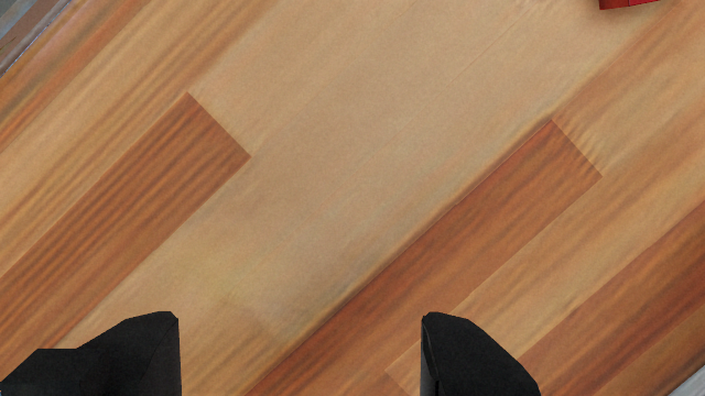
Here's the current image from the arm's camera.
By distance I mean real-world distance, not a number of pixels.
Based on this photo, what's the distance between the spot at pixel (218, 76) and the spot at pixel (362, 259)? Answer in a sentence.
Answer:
Between the spot at pixel (218, 76) and the spot at pixel (362, 259), the distance is 81 millimetres.
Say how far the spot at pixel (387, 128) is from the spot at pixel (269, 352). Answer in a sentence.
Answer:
Measured in 3D, the distance from the spot at pixel (387, 128) to the spot at pixel (269, 352) is 93 millimetres.
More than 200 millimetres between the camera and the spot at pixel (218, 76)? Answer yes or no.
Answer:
Yes
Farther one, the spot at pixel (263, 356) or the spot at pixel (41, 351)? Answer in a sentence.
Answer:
Between the spot at pixel (263, 356) and the spot at pixel (41, 351), the greater distance from the camera belongs to the spot at pixel (263, 356).
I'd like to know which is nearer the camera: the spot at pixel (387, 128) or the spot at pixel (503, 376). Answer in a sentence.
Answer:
Of the spot at pixel (503, 376) and the spot at pixel (387, 128), the one nearer the lens is the spot at pixel (503, 376).
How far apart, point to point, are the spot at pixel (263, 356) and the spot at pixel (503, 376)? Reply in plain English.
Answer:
Straight-line distance, the spot at pixel (263, 356) to the spot at pixel (503, 376): 163 millimetres.
